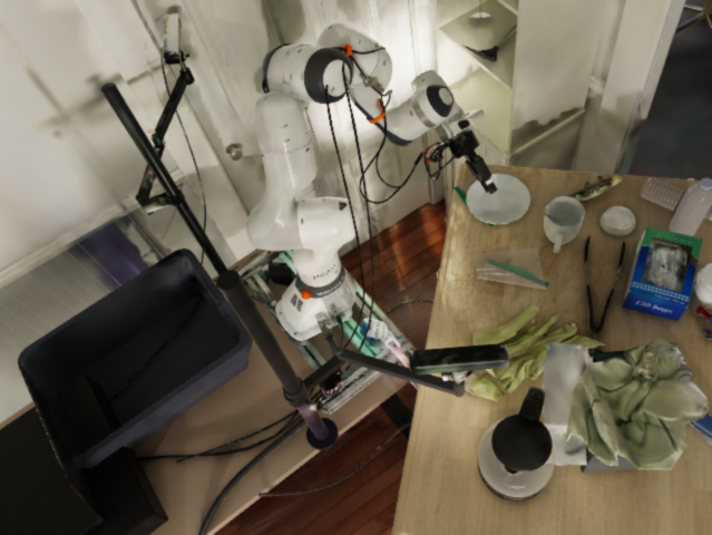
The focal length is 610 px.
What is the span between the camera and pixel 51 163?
1.670 m

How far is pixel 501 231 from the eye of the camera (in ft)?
5.434

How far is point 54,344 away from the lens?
1600 mm

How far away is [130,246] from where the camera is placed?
2.035 metres

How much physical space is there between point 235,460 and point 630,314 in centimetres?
103.1

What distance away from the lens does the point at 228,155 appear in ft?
6.535

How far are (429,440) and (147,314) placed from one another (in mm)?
861

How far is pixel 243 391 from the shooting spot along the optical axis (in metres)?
1.607

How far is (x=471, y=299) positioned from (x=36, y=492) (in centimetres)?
114.8

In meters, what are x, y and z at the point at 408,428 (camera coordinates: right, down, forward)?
(0.190, 0.586, 2.222)

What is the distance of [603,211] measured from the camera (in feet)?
5.383

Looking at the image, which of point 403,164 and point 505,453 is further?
point 403,164

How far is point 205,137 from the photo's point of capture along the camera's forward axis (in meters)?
1.883

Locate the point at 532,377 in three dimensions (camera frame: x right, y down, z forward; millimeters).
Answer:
(391, 244, 1358)

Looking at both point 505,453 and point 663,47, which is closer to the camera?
point 505,453

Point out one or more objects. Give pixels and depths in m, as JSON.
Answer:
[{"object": "glass kettle", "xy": [525, 445], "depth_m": 1.159}, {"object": "zip bag box", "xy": [641, 295], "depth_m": 1.425}, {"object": "light green cloth", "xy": [515, 375], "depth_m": 1.377}, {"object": "pale green cloth", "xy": [616, 407], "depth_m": 1.155}]

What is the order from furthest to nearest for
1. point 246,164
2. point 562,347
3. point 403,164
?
point 403,164, point 246,164, point 562,347

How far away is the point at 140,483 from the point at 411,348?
0.736 meters
